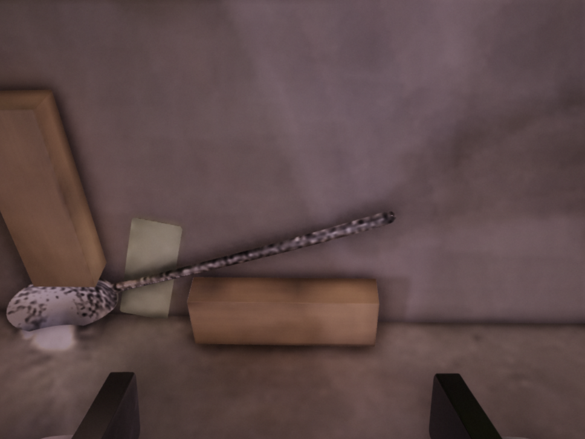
In image space, the end effector points at pixel (108, 110) after moving up.
In image space, the end effector points at pixel (506, 71) after moving up.
In image space, the end effector points at pixel (524, 214) after moving up.
The estimated depth of pixel (108, 110) from the camera is 18 cm.
